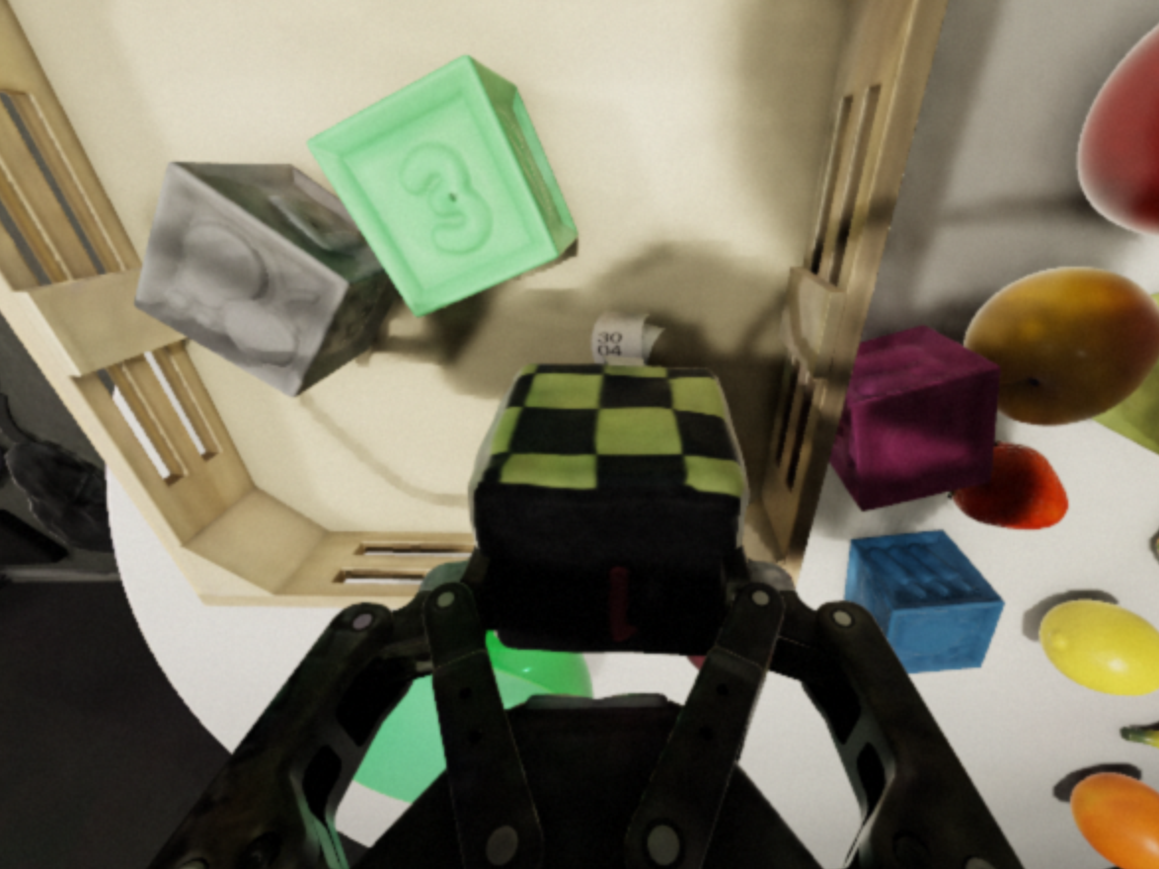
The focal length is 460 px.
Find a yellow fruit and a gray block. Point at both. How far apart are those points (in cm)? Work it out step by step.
Yellow fruit: at (1088, 340), depth ~ 15.8 cm
Gray block: at (314, 287), depth ~ 15.3 cm
Offset in the image plane ~ 26.3 cm
Depth offset = 15.8 - 15.3 = 0.5 cm
Total distance = sqrt(offset in the image plane**2 + depth offset**2) = sqrt(26.3**2 + 0.5**2) = 26.3 cm
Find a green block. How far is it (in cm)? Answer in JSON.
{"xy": [449, 133], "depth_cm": 13.3}
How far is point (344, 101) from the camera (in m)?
0.168
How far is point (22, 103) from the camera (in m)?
0.162
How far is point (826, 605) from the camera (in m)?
0.115
